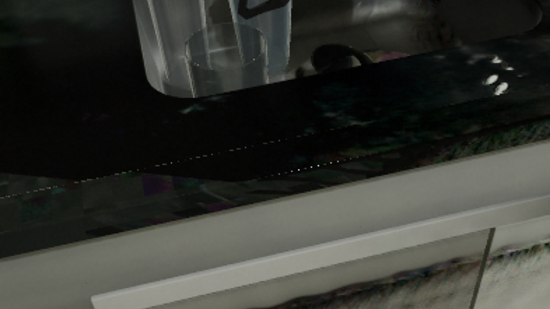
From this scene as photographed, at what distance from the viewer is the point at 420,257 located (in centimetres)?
77.3

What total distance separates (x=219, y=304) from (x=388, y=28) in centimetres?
50.0

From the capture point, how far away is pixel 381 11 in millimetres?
1008

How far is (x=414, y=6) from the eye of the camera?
1014mm

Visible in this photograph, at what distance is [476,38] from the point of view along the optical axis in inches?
35.59

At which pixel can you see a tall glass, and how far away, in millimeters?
(170,18), 843 millimeters

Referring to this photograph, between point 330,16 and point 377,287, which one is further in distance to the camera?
point 330,16

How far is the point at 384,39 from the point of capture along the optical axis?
982 millimetres

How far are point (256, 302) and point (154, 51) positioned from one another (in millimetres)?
386

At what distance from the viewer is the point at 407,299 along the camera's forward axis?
827 millimetres

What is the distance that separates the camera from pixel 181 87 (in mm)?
926

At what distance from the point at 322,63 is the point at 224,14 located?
0.535 feet

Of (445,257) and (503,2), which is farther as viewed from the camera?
(503,2)

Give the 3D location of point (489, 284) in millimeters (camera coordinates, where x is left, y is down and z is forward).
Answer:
(-272, 166, 850)

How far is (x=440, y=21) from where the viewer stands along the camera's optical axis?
99.3 centimetres

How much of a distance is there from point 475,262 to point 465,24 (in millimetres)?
333

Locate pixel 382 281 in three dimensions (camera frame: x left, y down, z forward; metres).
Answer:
(-0.127, 0.151, 0.787)
